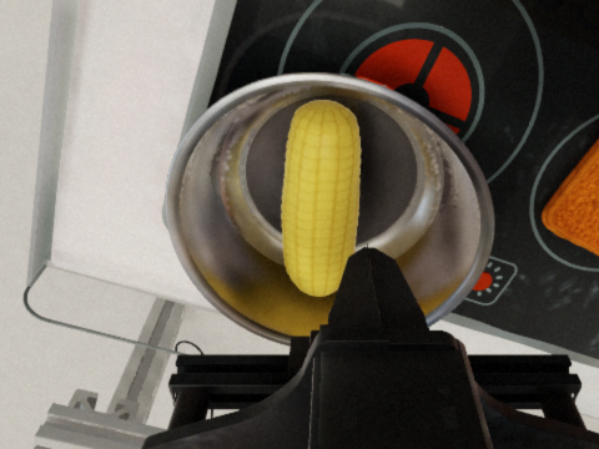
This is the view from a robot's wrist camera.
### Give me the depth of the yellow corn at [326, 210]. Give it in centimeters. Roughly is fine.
around 19 centimeters

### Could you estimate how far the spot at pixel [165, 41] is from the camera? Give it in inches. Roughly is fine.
around 8 inches

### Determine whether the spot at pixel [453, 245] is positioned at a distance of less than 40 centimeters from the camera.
yes

